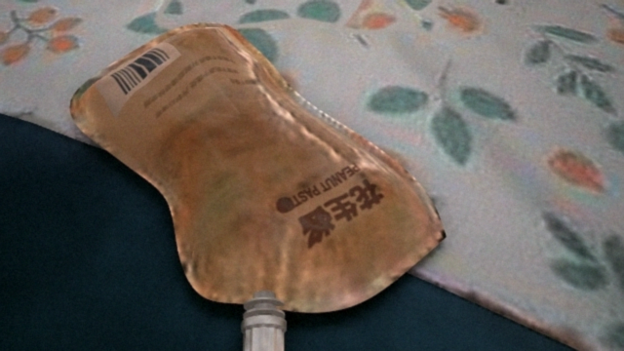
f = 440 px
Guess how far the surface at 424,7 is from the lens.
Roughly 11.9 inches
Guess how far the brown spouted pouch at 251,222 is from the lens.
Roughly 6.9 inches
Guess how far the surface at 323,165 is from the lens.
Roughly 7.7 inches
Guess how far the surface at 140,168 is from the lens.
Roughly 8.4 inches
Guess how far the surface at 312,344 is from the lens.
Roughly 6.8 inches
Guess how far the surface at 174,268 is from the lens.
Roughly 7.6 inches
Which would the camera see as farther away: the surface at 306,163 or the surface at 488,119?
The surface at 488,119
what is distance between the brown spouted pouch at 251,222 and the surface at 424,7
Roughly 8.3 inches
